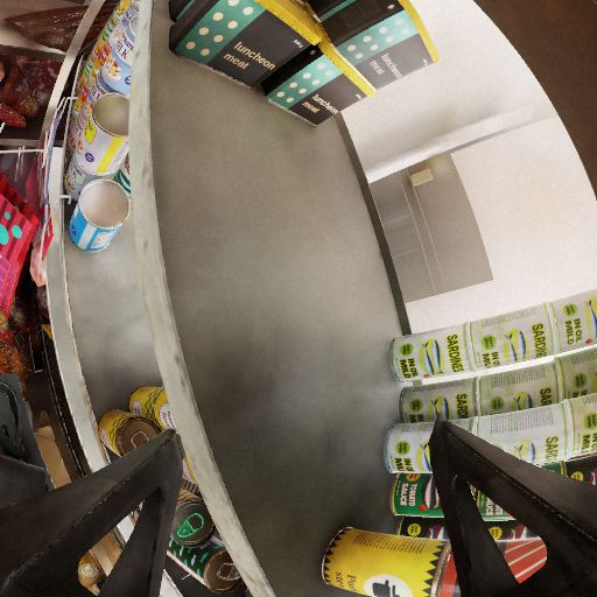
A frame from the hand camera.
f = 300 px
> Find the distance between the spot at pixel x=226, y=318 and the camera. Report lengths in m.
0.164
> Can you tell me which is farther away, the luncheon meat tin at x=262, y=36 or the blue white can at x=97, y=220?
blue white can
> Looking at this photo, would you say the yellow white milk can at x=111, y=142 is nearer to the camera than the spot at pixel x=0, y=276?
yes
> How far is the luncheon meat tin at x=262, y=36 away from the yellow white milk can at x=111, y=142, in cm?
20.5
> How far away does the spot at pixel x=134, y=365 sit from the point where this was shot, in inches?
14.8
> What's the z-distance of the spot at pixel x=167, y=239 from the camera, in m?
0.145
